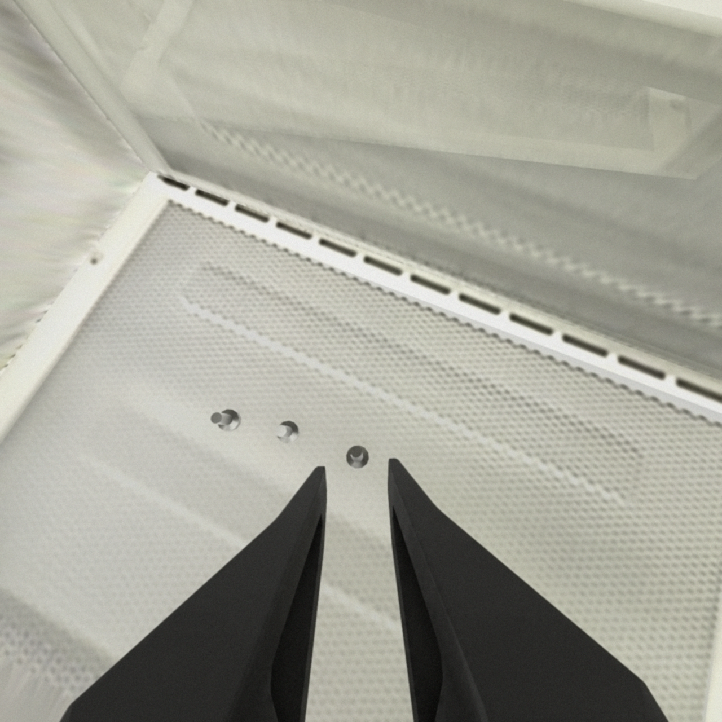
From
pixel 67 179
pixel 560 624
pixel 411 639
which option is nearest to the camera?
pixel 560 624

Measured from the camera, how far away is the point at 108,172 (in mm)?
150

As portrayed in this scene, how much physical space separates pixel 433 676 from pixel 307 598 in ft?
0.112

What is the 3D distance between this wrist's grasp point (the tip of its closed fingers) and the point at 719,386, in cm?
15.6

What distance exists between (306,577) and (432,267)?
0.126 meters

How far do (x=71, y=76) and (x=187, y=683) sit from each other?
198mm

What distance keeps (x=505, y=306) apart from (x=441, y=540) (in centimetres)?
11.4

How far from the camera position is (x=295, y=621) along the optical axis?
8.1cm

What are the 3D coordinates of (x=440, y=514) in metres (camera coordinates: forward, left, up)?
(0.070, -0.018, -0.034)

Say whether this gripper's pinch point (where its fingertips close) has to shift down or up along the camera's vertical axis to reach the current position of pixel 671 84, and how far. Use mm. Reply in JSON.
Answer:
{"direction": "up", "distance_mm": 92}

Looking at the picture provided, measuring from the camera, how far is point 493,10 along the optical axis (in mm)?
60

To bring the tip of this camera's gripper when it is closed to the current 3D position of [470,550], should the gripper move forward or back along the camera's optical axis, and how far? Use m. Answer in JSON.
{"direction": "back", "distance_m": 0.052}

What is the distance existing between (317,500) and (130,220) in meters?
0.170

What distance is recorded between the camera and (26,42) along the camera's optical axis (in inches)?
4.34

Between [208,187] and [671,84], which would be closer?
[671,84]

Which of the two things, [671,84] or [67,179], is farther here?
[67,179]

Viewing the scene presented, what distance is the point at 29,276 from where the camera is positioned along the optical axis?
0.137 m

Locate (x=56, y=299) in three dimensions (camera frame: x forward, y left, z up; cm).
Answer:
(15.0, 14.5, 2.9)

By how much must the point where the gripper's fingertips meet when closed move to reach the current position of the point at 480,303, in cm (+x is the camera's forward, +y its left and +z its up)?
(3.5, -5.6, 6.6)

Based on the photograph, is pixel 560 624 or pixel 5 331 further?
pixel 5 331

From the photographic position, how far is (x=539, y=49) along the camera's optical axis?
0.205 feet

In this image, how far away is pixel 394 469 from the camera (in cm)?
9.6

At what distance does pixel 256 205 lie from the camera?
0.512 feet

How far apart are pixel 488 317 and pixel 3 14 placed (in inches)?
7.96

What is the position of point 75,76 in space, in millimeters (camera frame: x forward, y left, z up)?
(125, 113, 113)

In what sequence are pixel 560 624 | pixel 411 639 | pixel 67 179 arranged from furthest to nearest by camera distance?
pixel 67 179 → pixel 411 639 → pixel 560 624

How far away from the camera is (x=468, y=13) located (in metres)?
0.062
